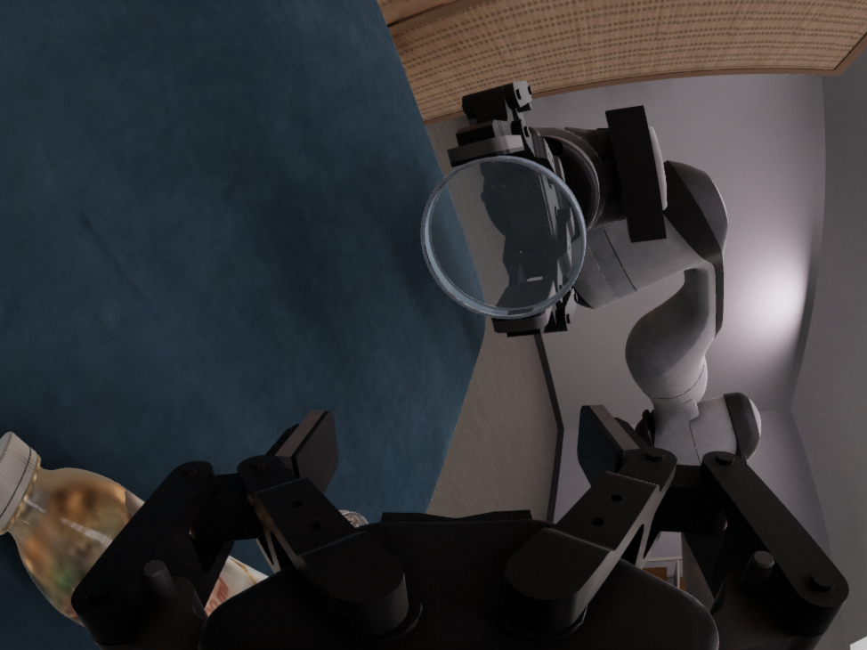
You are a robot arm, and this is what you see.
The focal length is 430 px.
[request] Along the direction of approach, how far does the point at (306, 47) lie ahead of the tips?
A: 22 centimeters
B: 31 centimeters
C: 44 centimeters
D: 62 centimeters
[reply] A
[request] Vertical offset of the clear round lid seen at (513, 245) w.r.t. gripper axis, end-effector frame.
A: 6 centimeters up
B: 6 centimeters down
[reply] A
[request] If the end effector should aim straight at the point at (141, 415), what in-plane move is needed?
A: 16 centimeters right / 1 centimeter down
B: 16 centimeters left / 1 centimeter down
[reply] B
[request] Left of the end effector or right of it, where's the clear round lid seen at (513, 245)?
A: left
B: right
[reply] B
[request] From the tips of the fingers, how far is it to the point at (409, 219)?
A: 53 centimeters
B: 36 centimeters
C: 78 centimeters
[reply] B
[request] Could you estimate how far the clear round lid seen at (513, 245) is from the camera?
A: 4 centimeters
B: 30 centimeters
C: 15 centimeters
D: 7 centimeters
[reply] C
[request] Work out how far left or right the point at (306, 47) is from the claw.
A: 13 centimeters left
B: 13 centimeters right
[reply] A
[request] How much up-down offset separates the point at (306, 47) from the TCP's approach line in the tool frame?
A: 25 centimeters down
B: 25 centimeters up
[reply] B
